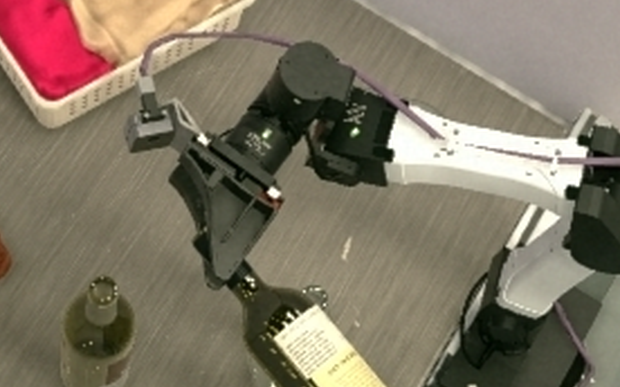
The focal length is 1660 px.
Q1. Note to self: check how much farther the spot at pixel 315,3 is from the camera than the dark wine bottle near 320,354. (in feet) A rough figure will do.
A1. 2 ft

Q2. Ranking the spot at pixel 589,140 and the spot at pixel 5,199 by distance from the camera, which comes out farther?
A2. the spot at pixel 5,199

Q3. quick q: the spot at pixel 55,356 under 3 ft from the cam? Reply YES or NO.
A3. NO

Q4. The spot at pixel 189,28 is less than 4 ft from camera, true? Reply YES or NO.
A4. NO

Q5. Give me the depth of the spot at pixel 214,86. (in feet) A rough figure will do.
A5. 7 ft

Q6. How far does the spot at pixel 149,34 lie from the point of view of this shot? (in feet) A rough figure will do.
A6. 6 ft

Q7. What's the 3D distance the spot at pixel 315,3 to the spot at pixel 55,356? (in feet) A rough figure will do.
A7. 2 ft

